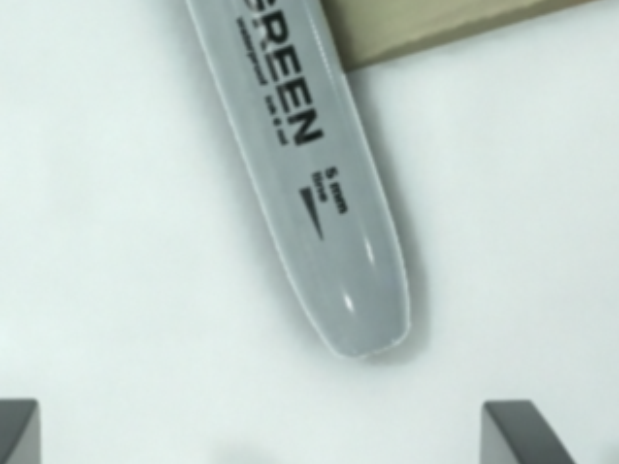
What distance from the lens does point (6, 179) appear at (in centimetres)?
23.4

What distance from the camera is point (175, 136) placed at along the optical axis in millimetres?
234

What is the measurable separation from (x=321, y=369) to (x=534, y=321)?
42 mm

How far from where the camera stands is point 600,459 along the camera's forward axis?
256 mm

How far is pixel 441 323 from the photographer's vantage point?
0.247 m

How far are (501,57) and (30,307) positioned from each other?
10.0 cm

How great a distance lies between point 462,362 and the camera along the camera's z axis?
0.249 m

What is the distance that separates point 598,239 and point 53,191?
10.3 cm

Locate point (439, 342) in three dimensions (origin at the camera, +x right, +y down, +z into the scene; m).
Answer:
(0.025, 0.021, 0.248)

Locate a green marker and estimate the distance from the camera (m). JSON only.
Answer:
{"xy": [257, 39], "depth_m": 0.215}

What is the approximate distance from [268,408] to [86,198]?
0.054m

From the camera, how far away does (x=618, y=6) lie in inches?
9.28

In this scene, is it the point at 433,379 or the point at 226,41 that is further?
the point at 433,379

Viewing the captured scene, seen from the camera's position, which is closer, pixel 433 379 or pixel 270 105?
pixel 270 105

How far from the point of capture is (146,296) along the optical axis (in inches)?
9.48

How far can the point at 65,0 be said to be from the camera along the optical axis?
227 mm

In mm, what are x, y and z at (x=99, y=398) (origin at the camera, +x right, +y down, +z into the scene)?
(-40, 32, 245)
